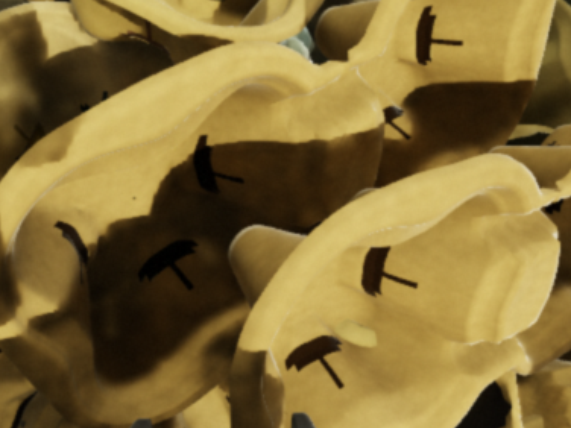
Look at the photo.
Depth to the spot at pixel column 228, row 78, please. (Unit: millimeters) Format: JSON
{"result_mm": 113}
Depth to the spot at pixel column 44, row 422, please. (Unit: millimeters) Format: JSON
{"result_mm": 156}
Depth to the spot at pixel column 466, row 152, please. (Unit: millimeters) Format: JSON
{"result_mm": 226}
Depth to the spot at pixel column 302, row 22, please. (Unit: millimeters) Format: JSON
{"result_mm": 174}
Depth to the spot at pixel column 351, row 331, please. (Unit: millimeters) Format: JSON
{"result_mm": 190}
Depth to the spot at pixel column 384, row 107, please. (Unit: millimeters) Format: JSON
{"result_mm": 224}
